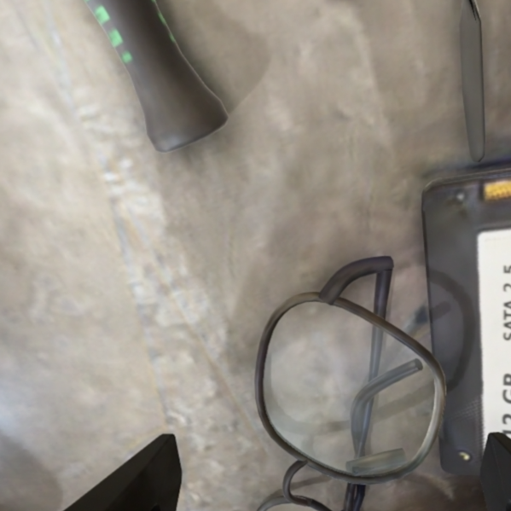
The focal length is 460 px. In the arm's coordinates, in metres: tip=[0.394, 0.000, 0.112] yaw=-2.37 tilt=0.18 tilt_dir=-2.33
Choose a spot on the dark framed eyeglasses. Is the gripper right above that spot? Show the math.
Dark framed eyeglasses: pixel (360, 405)
Spot straight below the gripper: (319, 409)
Gap right in the picture ≈ 0.010 m
Gap up in the picture ≈ 0.003 m
Picture right, in the arm's axes = (cos(yaw), sin(yaw)) = (cos(-2.37), sin(-2.37)) = (-0.717, -0.697)
Picture up, in the arm's axes = (-sin(yaw), cos(yaw)) = (0.697, -0.717)
Move = gap right × picture right + gap up × picture up = 0.010 × (-0.717, -0.697) + 0.003 × (0.697, -0.717) = (-0.005, -0.009) m
New position = tip + move = (0.394, 0.000) + (-0.005, -0.009) = (0.389, -0.009) m
Distance to move = √((-0.005)² + (-0.009)²) = 0.010 m
Lined up (within 0.02 m)? 0.010 < 0.02, so yes
